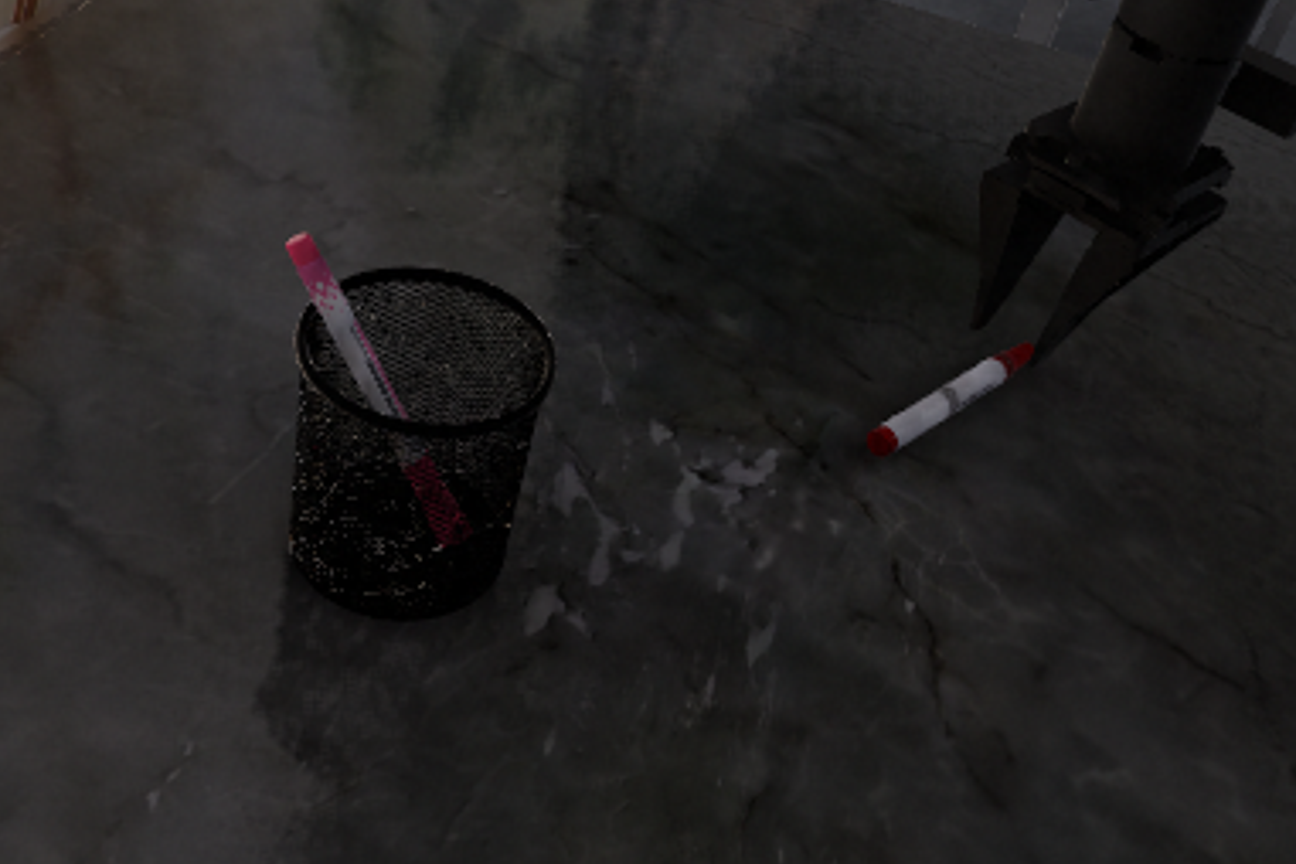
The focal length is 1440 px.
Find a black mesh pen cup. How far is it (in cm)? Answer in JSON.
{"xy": [341, 566], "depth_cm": 53.6}
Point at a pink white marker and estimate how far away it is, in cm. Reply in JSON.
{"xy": [345, 328], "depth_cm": 49.5}
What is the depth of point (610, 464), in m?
0.619
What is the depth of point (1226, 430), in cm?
74.3
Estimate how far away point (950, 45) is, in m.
1.063
